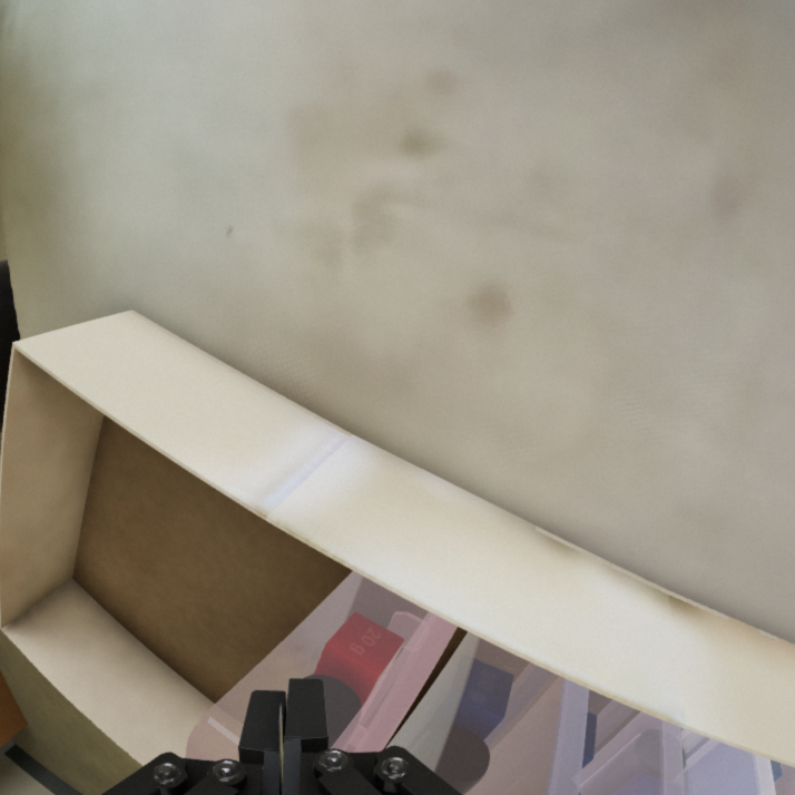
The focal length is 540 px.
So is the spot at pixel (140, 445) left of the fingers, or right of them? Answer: left
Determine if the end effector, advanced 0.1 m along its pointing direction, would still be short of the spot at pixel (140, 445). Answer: yes
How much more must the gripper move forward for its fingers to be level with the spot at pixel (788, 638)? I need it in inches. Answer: 0.9 in
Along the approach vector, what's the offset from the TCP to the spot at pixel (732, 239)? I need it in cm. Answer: 2.4 cm
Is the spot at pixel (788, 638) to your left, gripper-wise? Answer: no
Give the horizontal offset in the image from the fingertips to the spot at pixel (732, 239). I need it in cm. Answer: right: 12.5 cm
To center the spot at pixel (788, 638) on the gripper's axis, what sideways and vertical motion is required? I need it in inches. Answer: right: 7.3 in, down: 1.1 in
